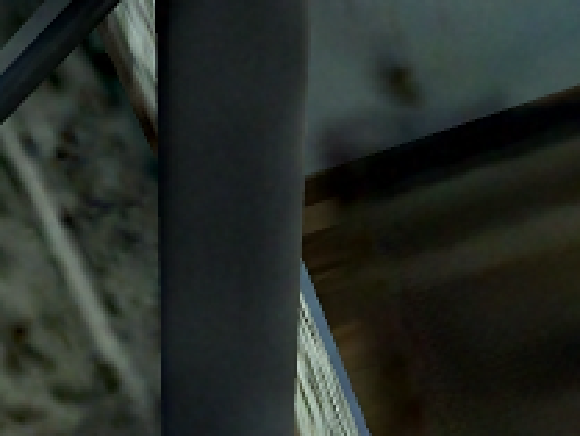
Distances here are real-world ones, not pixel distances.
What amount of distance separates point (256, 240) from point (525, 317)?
652 mm

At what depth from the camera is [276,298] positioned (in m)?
0.143

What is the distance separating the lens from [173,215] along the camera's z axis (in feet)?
0.449

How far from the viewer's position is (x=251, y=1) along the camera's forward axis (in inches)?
5.04

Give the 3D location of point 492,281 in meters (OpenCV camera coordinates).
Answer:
(0.145, 0.046, 0.817)

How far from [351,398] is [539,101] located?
831 millimetres

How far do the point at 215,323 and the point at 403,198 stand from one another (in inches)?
32.78

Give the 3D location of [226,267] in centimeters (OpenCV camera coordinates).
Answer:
(-0.8, 0.6, 14.1)

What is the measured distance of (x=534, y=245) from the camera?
0.840 m

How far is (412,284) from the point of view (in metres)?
0.849

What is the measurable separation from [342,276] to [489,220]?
12.2 cm

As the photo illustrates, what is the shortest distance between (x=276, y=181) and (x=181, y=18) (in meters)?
0.023

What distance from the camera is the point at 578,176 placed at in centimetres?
90.4

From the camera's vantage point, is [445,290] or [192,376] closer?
[192,376]

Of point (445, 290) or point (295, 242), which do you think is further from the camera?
point (445, 290)

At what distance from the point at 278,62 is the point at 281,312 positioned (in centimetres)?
3.3

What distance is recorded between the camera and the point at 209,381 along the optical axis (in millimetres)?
147

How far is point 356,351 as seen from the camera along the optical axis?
800mm

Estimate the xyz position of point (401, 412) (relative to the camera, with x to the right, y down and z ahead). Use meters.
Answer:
(0.071, 0.125, 0.727)

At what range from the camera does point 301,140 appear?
0.136 metres
